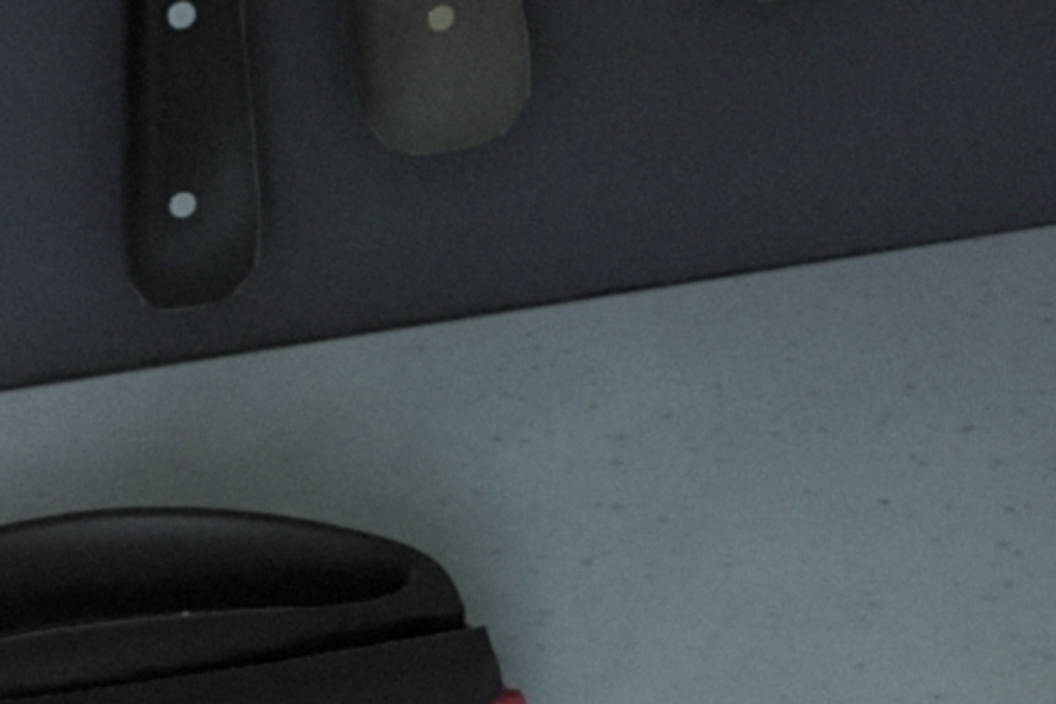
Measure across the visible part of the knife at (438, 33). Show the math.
True span ≈ 3.1 cm
Opposite edges: (347, 39), (525, 29)
Span in pixels = sqrt((525 - 347)^2 + (39 - 29)^2) = 178 px
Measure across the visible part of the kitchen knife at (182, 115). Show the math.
True span ≈ 2.3 cm
Opposite edges: (120, 115), (252, 115)
Span in pixels = 252 - 120 = 132 px
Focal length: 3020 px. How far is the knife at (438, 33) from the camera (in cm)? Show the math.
Distance = focal length * true span / span in pixels = 3020 * 3.1 / 178 = 52.6 cm
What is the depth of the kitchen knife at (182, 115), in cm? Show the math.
Distance = focal length * true span / span in pixels = 3020 * 2.3 / 132 = 52.6 cm
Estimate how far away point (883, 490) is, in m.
0.526
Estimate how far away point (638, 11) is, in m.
0.555
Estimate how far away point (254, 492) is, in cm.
52.9
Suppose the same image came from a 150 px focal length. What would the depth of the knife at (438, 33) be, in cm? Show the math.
Distance = focal length * true span / span in pixels = 150 * 3.1 / 178 = 2.6 cm
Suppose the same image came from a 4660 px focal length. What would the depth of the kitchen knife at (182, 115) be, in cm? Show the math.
Distance = focal length * true span / span in pixels = 4660 * 2.3 / 132 = 81.2 cm
